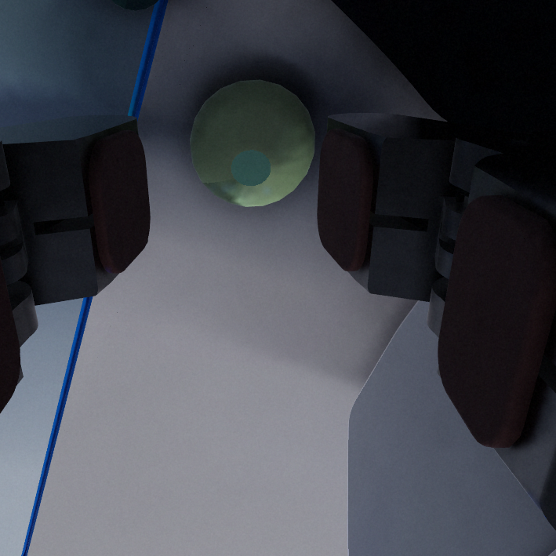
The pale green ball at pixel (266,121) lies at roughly 159 mm from the camera.
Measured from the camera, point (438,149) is 101 mm away.
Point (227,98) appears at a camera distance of 162 mm.
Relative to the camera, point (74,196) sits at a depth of 103 mm.
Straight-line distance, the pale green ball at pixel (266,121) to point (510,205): 108 mm.
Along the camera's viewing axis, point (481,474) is 147 mm out.
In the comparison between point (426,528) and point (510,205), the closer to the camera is point (510,205).
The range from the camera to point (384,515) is 183 mm.
